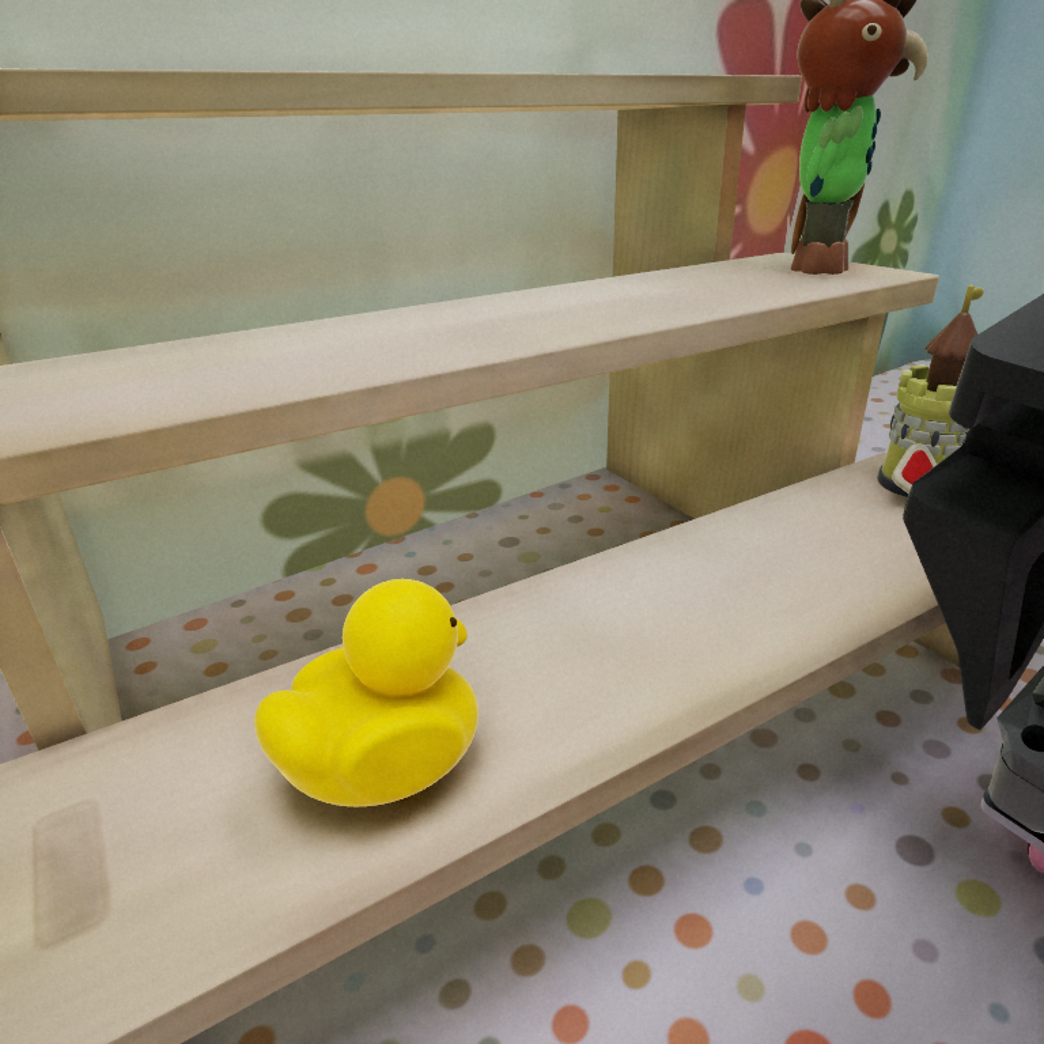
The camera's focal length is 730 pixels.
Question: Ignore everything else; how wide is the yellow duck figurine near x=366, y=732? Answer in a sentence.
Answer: The span of the yellow duck figurine near x=366, y=732 from edge to edge is 38 mm.

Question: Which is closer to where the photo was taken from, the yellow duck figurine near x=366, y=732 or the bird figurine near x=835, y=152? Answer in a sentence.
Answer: When the yellow duck figurine near x=366, y=732 and the bird figurine near x=835, y=152 are compared by distance to the camera, the closer is the yellow duck figurine.

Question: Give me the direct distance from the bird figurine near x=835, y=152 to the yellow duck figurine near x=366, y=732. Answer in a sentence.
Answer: Measured point to point, the bird figurine near x=835, y=152 and the yellow duck figurine near x=366, y=732 are 220 mm apart.

